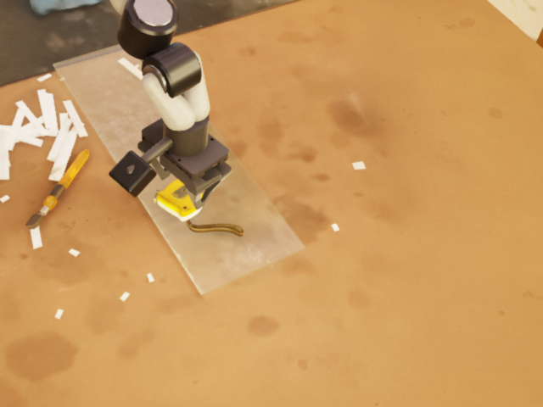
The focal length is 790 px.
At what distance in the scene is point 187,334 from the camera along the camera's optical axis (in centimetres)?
99.6

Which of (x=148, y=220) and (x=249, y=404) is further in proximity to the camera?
(x=148, y=220)

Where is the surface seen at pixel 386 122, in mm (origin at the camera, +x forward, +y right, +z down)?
(1281, 187, -132)

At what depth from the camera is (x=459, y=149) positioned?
4.134 feet

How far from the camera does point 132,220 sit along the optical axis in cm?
109.9

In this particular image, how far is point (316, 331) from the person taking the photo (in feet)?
3.35

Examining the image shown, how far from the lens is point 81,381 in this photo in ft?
3.08

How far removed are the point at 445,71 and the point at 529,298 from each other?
0.47 metres

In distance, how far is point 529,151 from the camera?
4.184 feet

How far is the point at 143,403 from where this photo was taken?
0.93m

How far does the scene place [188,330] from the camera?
1000 millimetres

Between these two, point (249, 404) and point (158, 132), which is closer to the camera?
point (249, 404)

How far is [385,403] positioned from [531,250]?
0.35m

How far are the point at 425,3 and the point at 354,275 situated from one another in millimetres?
660

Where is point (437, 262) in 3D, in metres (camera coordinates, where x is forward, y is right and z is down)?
(1.112, 0.234, 0.083)

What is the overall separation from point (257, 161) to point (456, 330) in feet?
1.26

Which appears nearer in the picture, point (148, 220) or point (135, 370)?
point (135, 370)
